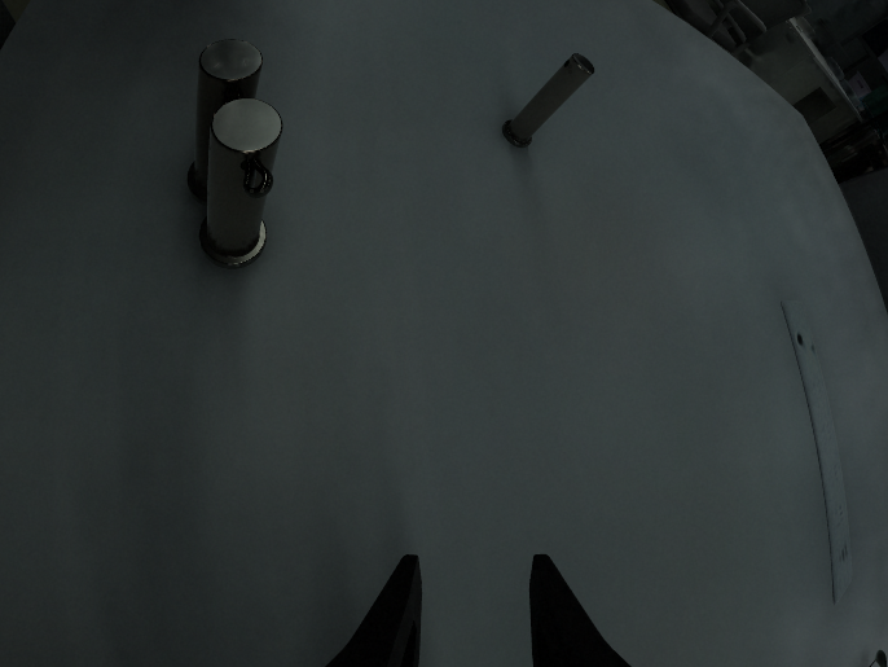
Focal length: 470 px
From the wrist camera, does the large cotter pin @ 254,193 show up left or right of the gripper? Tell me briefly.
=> I'm going with left.
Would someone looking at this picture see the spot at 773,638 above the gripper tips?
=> No.
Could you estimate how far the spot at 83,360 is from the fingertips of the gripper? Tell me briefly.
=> That's about 5.6 in.
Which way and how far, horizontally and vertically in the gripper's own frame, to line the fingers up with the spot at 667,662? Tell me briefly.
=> Shift 4.1 in right and 6.0 in down.
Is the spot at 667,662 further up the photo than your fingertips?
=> No.
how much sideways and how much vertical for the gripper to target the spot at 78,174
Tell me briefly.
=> 6.2 in left and 3.6 in up, then it's aligned.
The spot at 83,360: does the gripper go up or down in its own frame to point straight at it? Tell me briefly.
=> Move up.
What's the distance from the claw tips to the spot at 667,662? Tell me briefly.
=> approx 7.4 in
